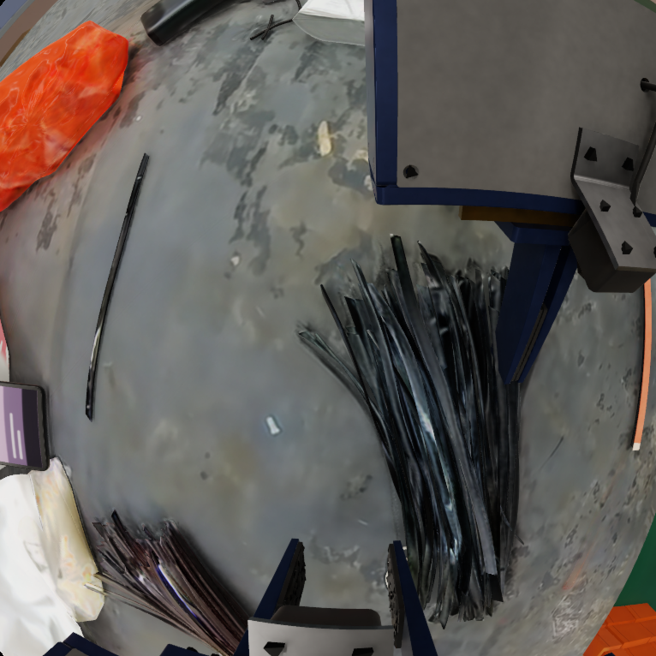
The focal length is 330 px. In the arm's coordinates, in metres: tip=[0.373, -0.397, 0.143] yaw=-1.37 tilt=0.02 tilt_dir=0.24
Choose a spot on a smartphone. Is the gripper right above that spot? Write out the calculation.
Smartphone: pixel (15, 432)
Where the gripper would land: (349, 524)
Gap right in the picture ≈ -0.281 m
Gap up in the picture ≈ 0.033 m
Picture right, in the arm's axes = (cos(yaw), sin(yaw)) = (cos(-1.37), sin(-1.37)) = (0.199, -0.980)
Picture up, in the arm's axes = (-sin(yaw), cos(yaw)) = (0.980, 0.199)
Move = gap right × picture right + gap up × picture up = -0.281 × (0.199, -0.980) + 0.033 × (0.980, 0.199) = (-0.024, 0.282) m
Goal = tip + move = (0.373, -0.397) + (-0.024, 0.282) = (0.349, -0.115) m
Distance to move = √((-0.024)² + 0.282²) = 0.283 m
Lined up (within 0.02 m)? 0.283 ≥ 0.02, so no
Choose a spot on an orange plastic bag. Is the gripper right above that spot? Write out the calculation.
Orange plastic bag: pixel (50, 120)
Where the gripper would land: (349, 524)
Gap right in the picture ≈ -0.294 m
Gap up in the picture ≈ 0.321 m
Picture right, in the arm's axes = (cos(yaw), sin(yaw)) = (cos(-1.37), sin(-1.37)) = (0.199, -0.980)
Picture up, in the arm's axes = (-sin(yaw), cos(yaw)) = (0.980, 0.199)
Move = gap right × picture right + gap up × picture up = -0.294 × (0.199, -0.980) + 0.321 × (0.980, 0.199) = (0.256, 0.352) m
Goal = tip + move = (0.373, -0.397) + (0.256, 0.352) = (0.629, -0.045) m
Distance to move = √(0.256² + 0.352²) = 0.435 m
Lined up (within 0.02 m)? 0.435 ≥ 0.02, so no
